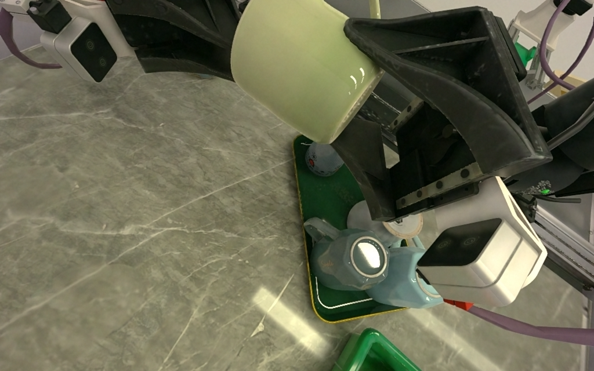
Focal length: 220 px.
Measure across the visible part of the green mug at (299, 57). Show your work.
Real span ≈ 11.1 cm
Opposite edges: (241, 16), (363, 103)
Span in the image = √((363 − 241)² + (103 − 16)²) = 150 px
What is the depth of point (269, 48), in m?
0.142
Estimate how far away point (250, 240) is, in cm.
35.1
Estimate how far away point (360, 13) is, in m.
0.640
